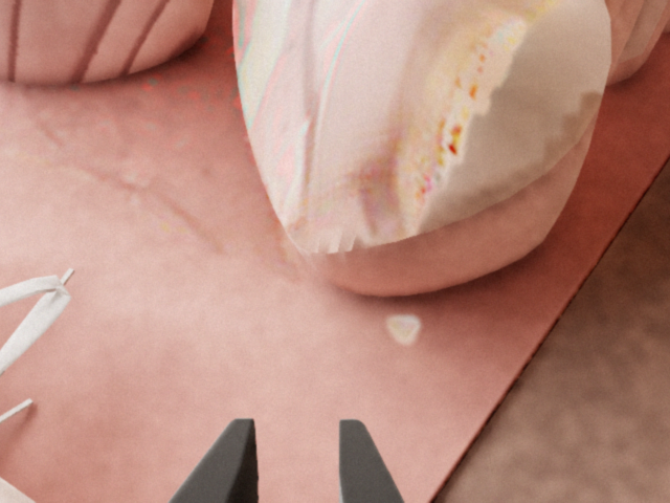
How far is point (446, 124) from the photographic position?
29.7 centimetres

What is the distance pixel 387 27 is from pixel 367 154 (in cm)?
4.6

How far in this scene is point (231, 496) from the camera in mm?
103

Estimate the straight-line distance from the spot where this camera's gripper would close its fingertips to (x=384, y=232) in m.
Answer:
0.20

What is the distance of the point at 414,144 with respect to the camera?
0.988 ft

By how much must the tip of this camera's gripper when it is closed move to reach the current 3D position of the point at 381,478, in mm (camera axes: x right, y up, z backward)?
(11, 2, 24)

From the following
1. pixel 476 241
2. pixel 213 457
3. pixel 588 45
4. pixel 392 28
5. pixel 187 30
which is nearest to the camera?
pixel 213 457

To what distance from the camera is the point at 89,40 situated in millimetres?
438

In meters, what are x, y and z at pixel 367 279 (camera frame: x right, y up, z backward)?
(0.013, -0.011, -0.369)

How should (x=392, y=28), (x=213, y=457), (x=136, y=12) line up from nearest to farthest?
(x=213, y=457), (x=392, y=28), (x=136, y=12)

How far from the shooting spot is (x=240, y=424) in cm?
12.3

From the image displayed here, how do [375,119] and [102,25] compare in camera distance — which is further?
[102,25]

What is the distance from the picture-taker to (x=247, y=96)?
41.0cm

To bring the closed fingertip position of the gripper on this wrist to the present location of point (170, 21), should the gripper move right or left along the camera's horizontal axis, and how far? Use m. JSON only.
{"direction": "left", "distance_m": 0.075}

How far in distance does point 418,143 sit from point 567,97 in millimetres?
56

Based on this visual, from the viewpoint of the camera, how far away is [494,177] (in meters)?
0.31

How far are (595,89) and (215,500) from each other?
0.833ft

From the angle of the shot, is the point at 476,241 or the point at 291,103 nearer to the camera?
the point at 476,241

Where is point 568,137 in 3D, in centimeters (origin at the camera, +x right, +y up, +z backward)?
(8.1, 3.9, -31.6)

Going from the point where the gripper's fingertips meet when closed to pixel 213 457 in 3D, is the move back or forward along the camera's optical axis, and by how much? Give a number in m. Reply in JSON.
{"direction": "back", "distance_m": 0.018}

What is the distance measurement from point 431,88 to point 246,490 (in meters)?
0.20

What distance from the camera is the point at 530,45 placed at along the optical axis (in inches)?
11.88

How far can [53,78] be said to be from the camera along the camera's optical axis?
462 millimetres

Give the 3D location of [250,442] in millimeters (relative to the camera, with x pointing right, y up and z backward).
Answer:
(-11, -25, -121)

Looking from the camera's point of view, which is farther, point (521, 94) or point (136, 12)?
point (136, 12)

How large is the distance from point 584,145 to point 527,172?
0.114 ft

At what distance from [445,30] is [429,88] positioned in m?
0.02
